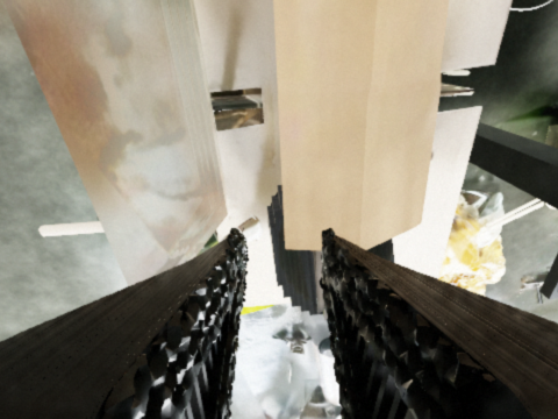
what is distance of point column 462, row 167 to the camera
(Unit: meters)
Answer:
0.241 meters
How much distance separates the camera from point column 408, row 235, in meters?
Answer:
0.272 meters
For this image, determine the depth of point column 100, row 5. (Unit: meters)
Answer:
0.134 meters
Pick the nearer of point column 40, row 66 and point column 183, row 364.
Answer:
Point column 183, row 364
